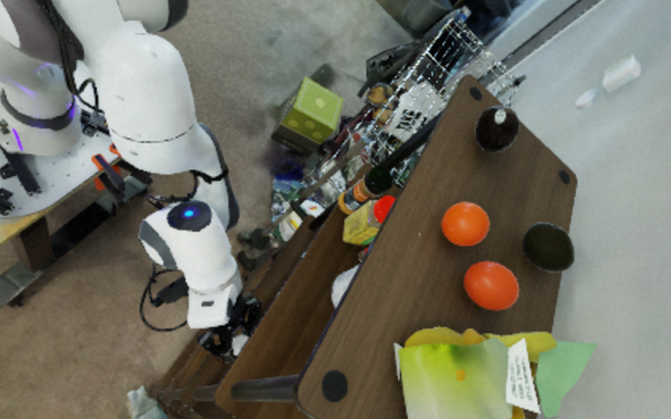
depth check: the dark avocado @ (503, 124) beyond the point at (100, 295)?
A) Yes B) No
B)

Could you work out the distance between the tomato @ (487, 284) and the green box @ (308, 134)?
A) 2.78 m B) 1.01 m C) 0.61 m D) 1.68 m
D)

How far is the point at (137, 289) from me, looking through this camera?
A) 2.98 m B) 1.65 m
B)

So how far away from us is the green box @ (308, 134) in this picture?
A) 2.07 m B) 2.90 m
A)

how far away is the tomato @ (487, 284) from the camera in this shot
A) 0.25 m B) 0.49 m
B)

